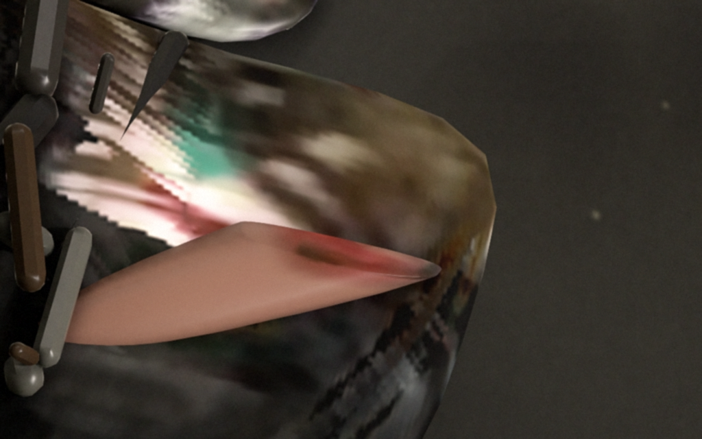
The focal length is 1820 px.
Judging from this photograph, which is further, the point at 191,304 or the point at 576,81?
the point at 576,81

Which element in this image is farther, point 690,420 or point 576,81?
point 576,81

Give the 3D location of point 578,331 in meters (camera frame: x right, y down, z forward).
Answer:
(0.055, 0.027, 0.436)

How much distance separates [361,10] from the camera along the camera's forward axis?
1.498ft

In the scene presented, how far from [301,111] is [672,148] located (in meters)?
0.109

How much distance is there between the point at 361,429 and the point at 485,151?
94 mm

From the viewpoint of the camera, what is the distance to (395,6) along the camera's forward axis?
46.0cm

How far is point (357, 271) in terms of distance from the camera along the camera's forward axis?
0.393 metres

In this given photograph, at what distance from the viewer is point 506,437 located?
419 millimetres

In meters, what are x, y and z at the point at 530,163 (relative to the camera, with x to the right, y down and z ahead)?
(0.045, -0.014, 0.452)

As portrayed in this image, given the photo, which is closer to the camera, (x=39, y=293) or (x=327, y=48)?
(x=39, y=293)

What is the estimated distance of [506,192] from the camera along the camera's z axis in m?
0.447

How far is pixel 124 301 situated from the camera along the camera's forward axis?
1.237ft

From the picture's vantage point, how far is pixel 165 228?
0.391 m

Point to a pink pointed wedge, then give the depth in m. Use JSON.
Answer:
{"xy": [245, 267], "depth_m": 0.385}

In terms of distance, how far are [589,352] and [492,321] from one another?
0.082 ft

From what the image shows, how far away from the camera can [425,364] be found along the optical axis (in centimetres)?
39.8

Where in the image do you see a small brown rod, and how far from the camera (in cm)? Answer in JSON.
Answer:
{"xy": [27, 199], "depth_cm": 36.9}

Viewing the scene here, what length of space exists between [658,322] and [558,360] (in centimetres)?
3.0
